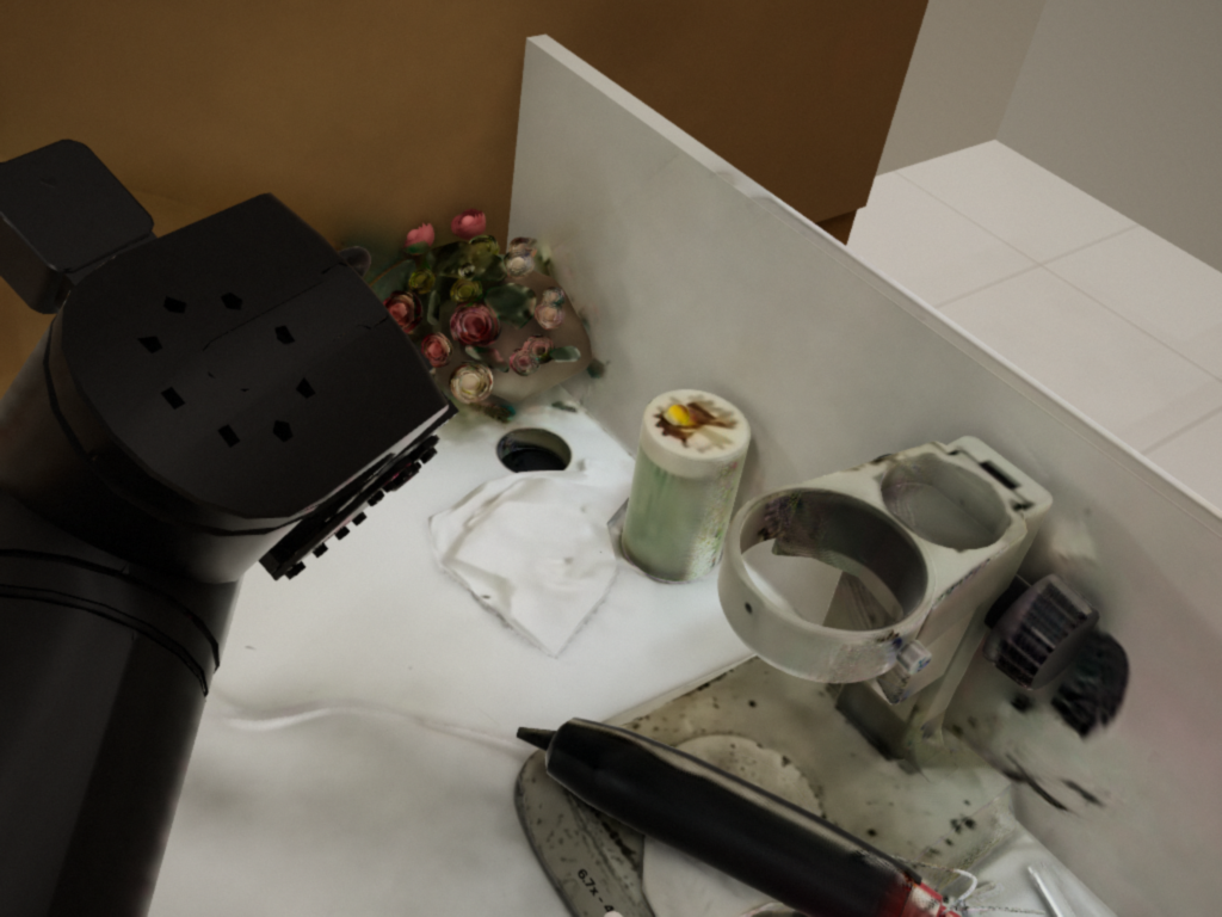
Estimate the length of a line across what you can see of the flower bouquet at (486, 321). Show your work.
Real size ≈ 12.3 cm
Edges: (444, 246), (529, 398)
Size in the image = √((529 − 444)² + (398 − 246)²) = 174 px
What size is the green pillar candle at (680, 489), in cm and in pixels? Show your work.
Real size ≈ 12.5 cm
Edges: (658, 578), (705, 391)
Size in the image = √((705 − 658)² + (578 − 391)²) = 193 px
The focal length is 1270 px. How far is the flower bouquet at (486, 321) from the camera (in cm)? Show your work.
Distance from the camera = focal length × real size ÷ size in the image = 1270 × 12.3 ÷ 174 = 89.8 cm
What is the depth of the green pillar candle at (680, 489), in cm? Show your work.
Distance from the camera = focal length × real size ÷ size in the image = 1270 × 12.5 ÷ 193 = 82.3 cm
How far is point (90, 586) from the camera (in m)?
0.29
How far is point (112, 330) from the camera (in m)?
0.29
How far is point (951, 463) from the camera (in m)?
0.61
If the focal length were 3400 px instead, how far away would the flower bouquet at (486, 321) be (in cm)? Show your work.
Distance from the camera = focal length × real size ÷ size in the image = 3400 × 12.3 ÷ 174 = 240.3 cm
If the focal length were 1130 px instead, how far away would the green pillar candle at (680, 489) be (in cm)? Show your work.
Distance from the camera = focal length × real size ÷ size in the image = 1130 × 12.5 ÷ 193 = 73.2 cm
